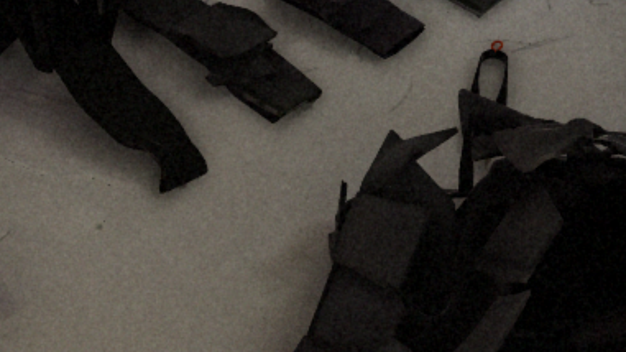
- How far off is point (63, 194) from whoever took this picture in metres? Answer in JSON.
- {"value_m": 1.22}
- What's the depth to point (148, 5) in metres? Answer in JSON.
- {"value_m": 1.33}
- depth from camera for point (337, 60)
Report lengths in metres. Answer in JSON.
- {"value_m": 1.31}
